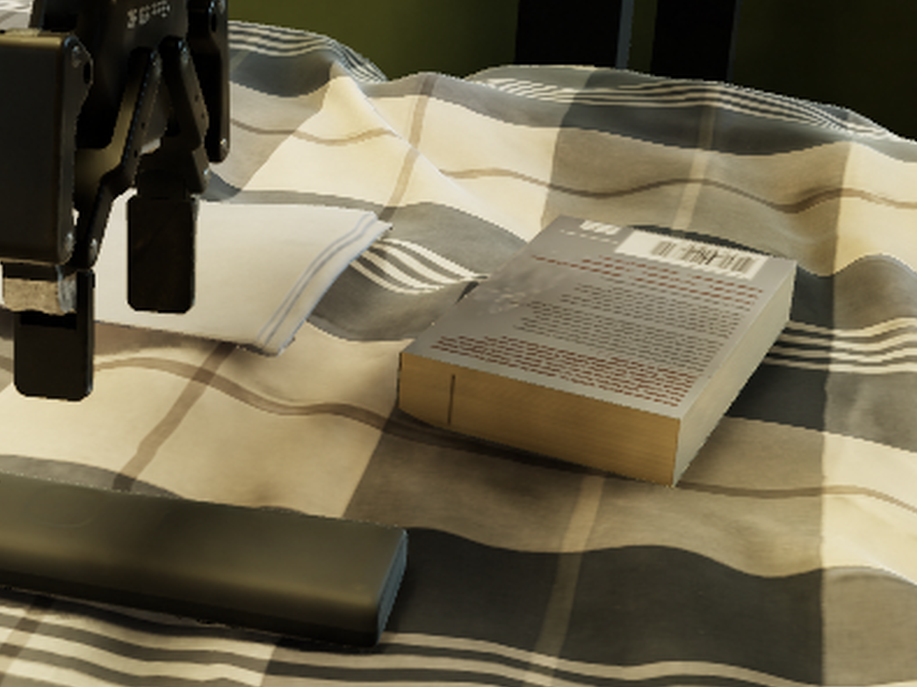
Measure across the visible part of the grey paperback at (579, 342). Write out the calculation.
Real size: about 12.0 cm
Endpoints: (441, 315), (749, 377)
Apparent size = sqrt((749 - 441)^2 + (377 - 315)^2) = 314 px
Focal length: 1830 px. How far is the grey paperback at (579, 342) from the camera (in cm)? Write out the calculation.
Distance = focal length * real size / apparent size = 1830 * 12.0 / 314 = 69.9 cm
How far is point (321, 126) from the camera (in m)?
0.994
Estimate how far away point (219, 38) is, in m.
0.583
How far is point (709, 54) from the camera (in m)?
2.134
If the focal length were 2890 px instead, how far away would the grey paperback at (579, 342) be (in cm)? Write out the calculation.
Distance = focal length * real size / apparent size = 2890 * 12.0 / 314 = 110.4 cm
